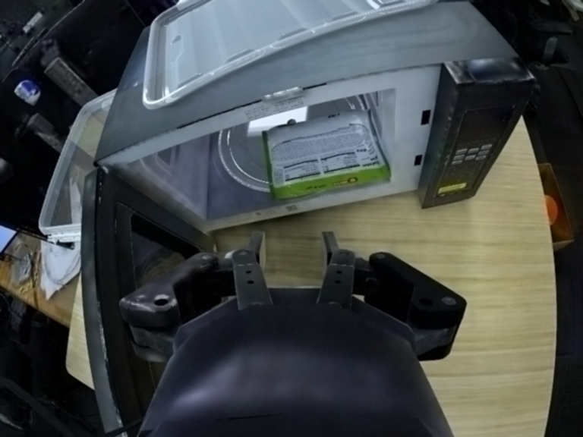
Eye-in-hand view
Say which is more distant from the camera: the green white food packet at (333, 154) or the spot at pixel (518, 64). green white food packet at (333, 154)
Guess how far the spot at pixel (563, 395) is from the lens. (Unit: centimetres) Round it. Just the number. 75
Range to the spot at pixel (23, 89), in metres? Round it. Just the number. 0.57
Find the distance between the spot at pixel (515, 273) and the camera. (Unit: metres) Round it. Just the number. 0.33
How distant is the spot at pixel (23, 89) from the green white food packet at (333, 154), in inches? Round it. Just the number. 37
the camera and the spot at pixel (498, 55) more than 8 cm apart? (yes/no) Yes
